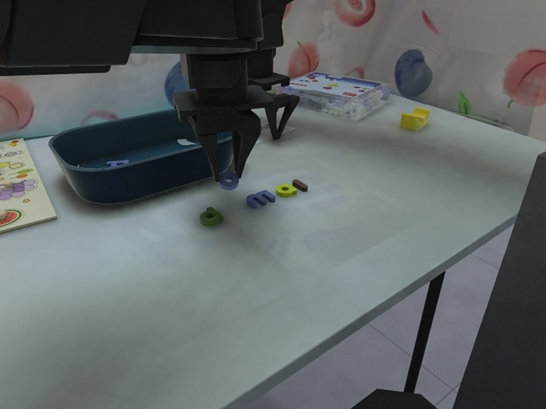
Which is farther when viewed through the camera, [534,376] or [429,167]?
[429,167]

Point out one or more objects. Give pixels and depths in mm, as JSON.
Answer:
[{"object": "plastic box", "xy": [319, 89], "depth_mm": 894}, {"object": "wooden puzzle board", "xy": [41, 211], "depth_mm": 541}, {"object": "yellow block", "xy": [418, 112], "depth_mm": 830}]

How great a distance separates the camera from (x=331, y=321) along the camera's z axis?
39.3 centimetres

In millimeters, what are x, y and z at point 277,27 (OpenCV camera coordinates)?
(7, -277, 690)

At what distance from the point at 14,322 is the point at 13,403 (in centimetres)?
8.9

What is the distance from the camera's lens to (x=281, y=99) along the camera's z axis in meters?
0.704

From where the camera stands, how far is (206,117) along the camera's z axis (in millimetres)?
459

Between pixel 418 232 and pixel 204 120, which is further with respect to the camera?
pixel 418 232

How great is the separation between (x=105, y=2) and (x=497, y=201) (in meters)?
0.526

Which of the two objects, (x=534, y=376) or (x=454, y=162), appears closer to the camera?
(x=534, y=376)

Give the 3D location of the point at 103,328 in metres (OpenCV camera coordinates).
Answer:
(-0.147, 0.107, 0.386)

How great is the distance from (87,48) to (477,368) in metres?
0.306

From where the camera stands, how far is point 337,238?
50.7cm

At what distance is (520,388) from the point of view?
0.252 metres

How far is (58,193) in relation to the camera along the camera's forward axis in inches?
23.29

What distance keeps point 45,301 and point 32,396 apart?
0.347 ft

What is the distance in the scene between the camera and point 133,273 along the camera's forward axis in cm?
45.1

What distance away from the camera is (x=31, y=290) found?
42.8 cm
